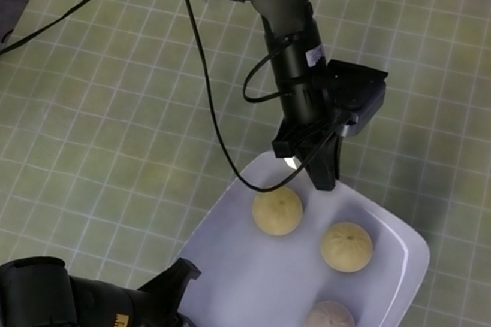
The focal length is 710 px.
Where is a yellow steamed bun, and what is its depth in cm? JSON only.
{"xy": [356, 245], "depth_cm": 74.2}
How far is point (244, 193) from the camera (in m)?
0.811
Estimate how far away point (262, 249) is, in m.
0.788
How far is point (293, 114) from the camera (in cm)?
74.6
